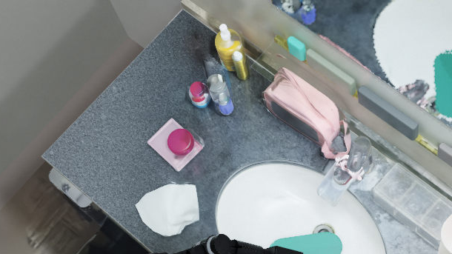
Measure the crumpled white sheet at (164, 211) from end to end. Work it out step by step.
Physical span ≈ 16.3 cm
Endpoints: (143, 221), (197, 198)
Span in pixels = √((197 − 143)² + (221 − 198)²) = 59 px
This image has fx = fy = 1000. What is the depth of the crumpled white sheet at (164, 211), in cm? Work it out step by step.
Distance from the camera = focal length × physical span ÷ span in pixels = 1000 × 16.3 ÷ 59 = 276.3 cm
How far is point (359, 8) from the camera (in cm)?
205.4
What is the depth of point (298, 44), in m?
2.477
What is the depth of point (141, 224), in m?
2.750
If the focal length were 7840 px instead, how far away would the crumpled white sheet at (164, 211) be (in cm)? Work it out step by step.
Distance from the camera = focal length × physical span ÷ span in pixels = 7840 × 16.3 ÷ 59 = 2166.0 cm
